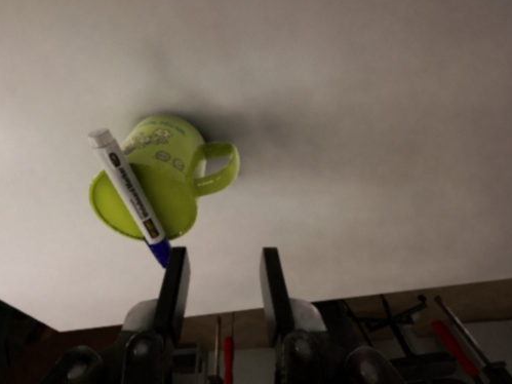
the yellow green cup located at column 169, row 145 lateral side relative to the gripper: left
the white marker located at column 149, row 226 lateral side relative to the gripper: left
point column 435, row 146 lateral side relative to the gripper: right
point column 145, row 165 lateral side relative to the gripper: left
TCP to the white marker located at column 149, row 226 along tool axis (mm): 48
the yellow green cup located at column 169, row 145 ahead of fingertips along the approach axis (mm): 96
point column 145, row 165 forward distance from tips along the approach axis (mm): 60
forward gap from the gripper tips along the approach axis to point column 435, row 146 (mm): 158
